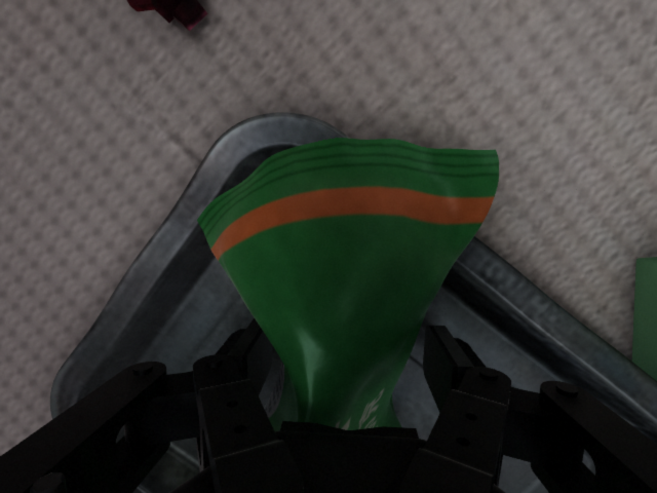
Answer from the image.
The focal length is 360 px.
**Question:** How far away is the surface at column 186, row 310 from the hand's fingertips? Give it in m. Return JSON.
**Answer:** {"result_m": 0.075}

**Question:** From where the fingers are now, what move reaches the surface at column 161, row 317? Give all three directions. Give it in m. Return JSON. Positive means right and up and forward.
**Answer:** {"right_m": -0.083, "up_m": 0.007, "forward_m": 0.009}

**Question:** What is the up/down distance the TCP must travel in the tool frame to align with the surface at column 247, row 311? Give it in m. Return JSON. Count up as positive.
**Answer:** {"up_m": 0.009}

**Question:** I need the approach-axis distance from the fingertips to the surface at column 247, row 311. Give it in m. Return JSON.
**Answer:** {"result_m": 0.012}

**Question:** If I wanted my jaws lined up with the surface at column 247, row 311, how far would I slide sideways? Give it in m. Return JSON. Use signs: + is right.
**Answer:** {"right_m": -0.045}

